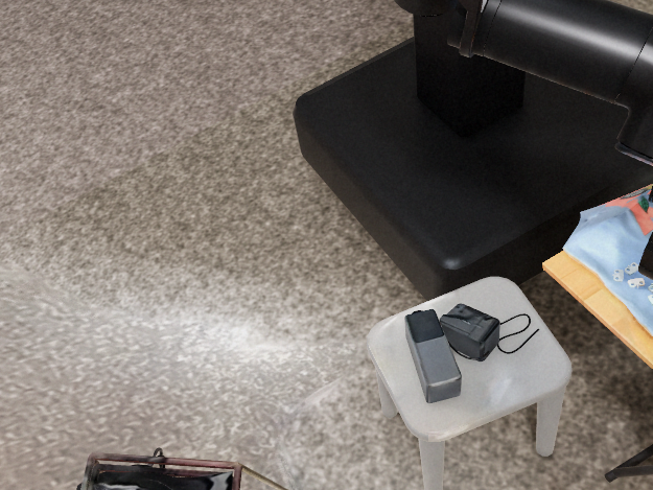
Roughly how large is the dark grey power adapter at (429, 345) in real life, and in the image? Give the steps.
Real size ≈ 13.9 cm
Edges: (419, 311), (447, 399)
Size in the image = √((447 − 419)² + (399 − 311)²) = 92 px
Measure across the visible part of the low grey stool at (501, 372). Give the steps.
Real size ≈ 27.1 cm
Edges: (400, 415), (561, 347)
Size in the image = √((561 − 400)² + (415 − 347)²) = 175 px
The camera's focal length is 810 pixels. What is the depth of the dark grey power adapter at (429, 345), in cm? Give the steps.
Depth = focal length × real size ÷ size in the image = 810 × 13.9 ÷ 92 = 122.4 cm
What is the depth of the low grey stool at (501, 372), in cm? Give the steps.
Depth = focal length × real size ÷ size in the image = 810 × 27.1 ÷ 175 = 125.4 cm
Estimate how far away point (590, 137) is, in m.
1.506
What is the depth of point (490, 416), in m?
1.213
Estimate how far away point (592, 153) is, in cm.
148.4
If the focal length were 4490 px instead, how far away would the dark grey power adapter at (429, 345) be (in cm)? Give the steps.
Depth = focal length × real size ÷ size in the image = 4490 × 13.9 ÷ 92 = 678.4 cm
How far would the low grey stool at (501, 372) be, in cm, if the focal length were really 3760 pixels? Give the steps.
Depth = focal length × real size ÷ size in the image = 3760 × 27.1 ÷ 175 = 582.3 cm
